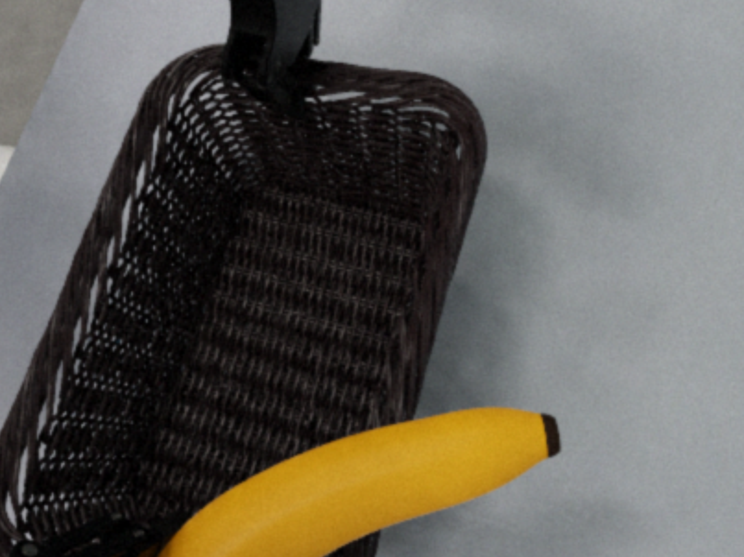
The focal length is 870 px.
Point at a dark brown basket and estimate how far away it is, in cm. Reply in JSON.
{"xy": [316, 299], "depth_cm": 52.9}
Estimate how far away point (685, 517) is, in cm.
46.8
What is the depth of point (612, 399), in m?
0.494
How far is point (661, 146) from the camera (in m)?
0.545
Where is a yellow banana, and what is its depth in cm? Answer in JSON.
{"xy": [336, 478], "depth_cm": 32.4}
